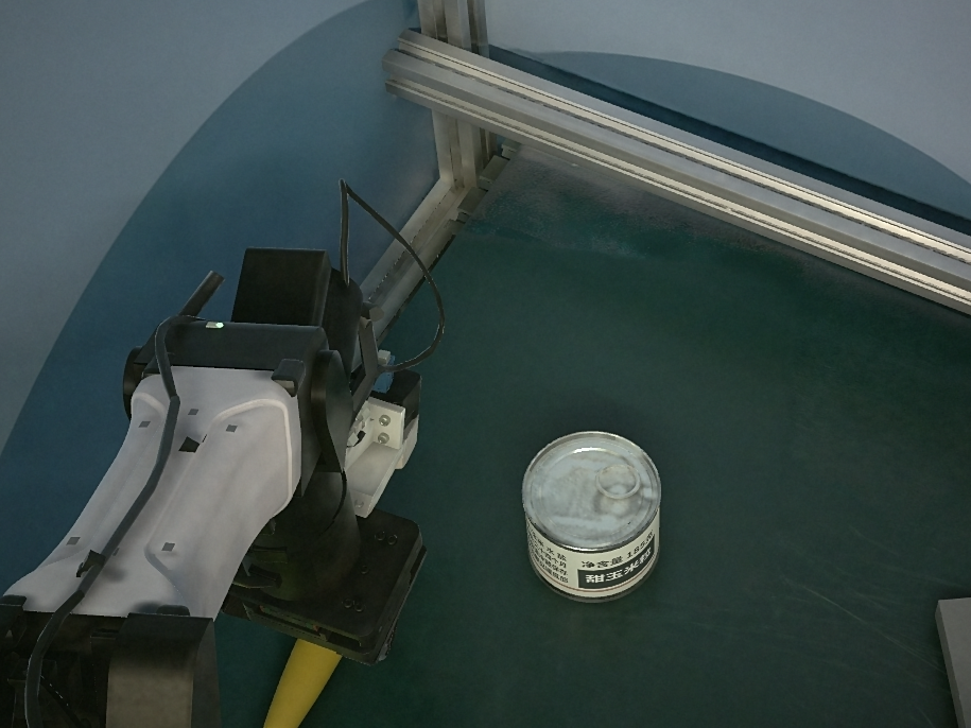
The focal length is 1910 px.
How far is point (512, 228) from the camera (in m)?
1.195
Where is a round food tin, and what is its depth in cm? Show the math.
Location: (574, 540)
Endpoints: (591, 430), (591, 602)
Size in the image = 602 - 430 = 172 px
True size ~ 9.3 cm
Distance from the camera = focal length * true size / size in the image = 1910 * 9.3 / 172 = 103.3 cm
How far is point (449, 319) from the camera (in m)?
1.156
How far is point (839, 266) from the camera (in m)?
1.166
